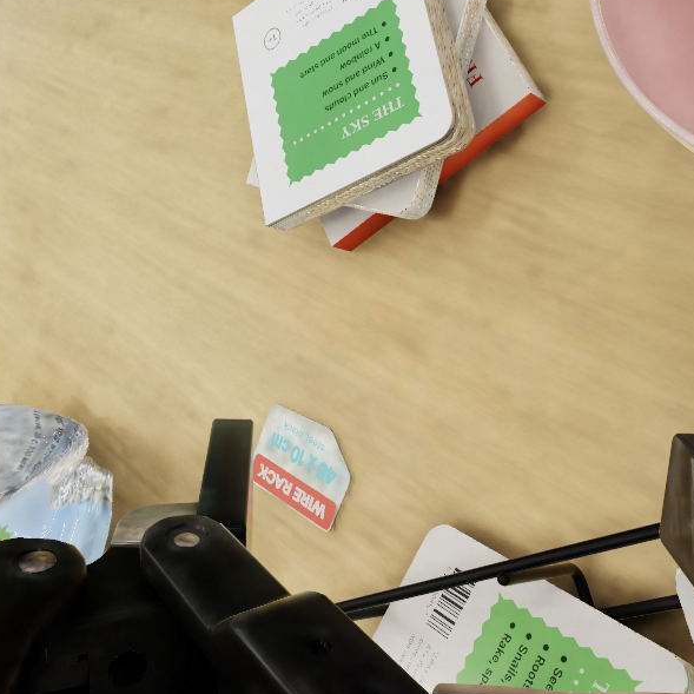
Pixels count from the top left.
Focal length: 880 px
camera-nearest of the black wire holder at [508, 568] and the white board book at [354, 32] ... black wire holder
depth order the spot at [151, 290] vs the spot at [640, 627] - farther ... spot at [151, 290]
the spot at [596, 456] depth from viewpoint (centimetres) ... 30.4
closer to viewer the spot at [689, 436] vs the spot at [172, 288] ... spot at [689, 436]
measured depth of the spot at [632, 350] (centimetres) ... 29.9
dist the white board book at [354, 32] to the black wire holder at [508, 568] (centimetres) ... 19.6
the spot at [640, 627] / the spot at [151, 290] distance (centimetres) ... 26.8
